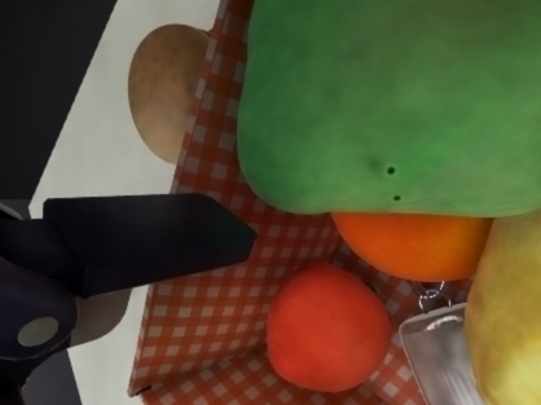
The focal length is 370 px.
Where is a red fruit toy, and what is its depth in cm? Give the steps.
Position in the image: (316, 328)
Edges: (269, 310), (388, 349)
Size in the image = √((388 − 269)² + (349 − 310)²) = 125 px
True size ≈ 4.8 cm
Depth = focal length × true size / size in the image = 370 × 4.8 / 125 = 14.2 cm
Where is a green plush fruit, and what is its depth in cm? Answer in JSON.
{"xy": [457, 122], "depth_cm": 6.6}
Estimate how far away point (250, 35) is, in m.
0.086
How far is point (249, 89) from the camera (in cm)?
8.6
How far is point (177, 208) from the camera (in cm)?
7.9
